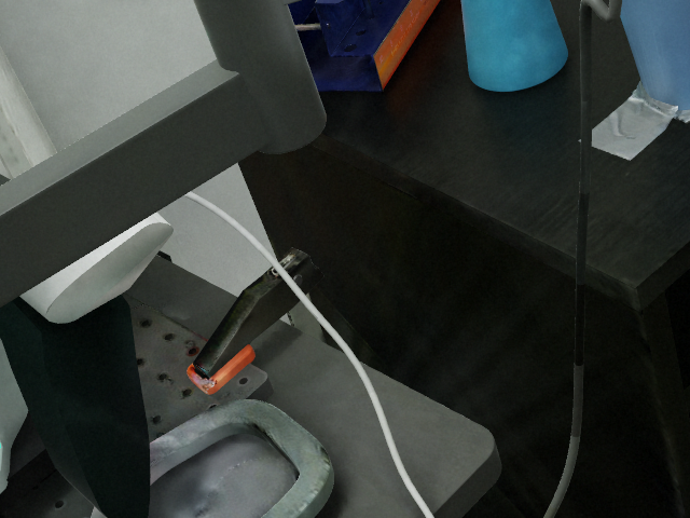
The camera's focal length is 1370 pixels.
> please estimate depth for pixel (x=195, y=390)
The range from the camera to pixel (x=195, y=390) is 33.0 in.
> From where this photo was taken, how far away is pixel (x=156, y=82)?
The distance between the camera and pixel (x=156, y=82) comes out to 85.1 in.
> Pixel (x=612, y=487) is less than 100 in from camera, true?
Yes.
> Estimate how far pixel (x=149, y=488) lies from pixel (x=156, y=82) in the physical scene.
The estimated distance from pixel (x=149, y=488) to pixel (x=156, y=82) is 58.1 in.
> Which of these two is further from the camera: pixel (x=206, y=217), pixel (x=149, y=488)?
Of pixel (x=206, y=217) and pixel (x=149, y=488), the one sitting further away is pixel (x=206, y=217).
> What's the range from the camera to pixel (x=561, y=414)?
Pixel (x=561, y=414) is at a depth of 40.2 in.
